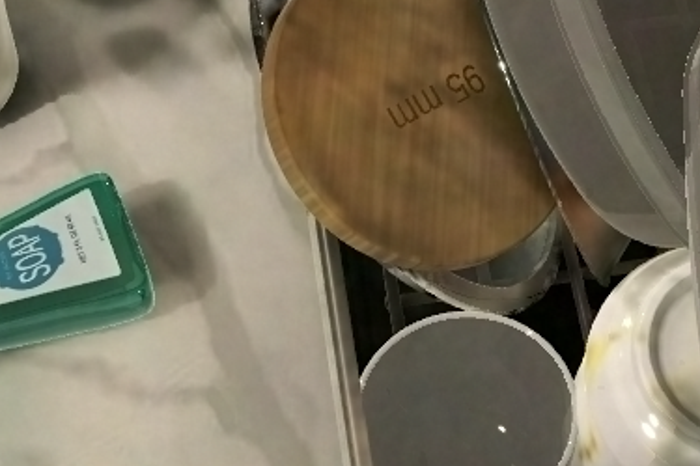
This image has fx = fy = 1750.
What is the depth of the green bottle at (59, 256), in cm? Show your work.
Actual size ≈ 5.0 cm
Edge pixels: (44, 194), (79, 333)
Size in pixels = √((79 − 44)² + (333 − 194)²) = 143 px
Distance = focal length × actual size / size in pixels = 1750 × 5.0 / 143 = 61.2 cm
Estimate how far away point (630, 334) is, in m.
0.468
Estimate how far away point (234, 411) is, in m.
0.604
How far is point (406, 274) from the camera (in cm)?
50.1
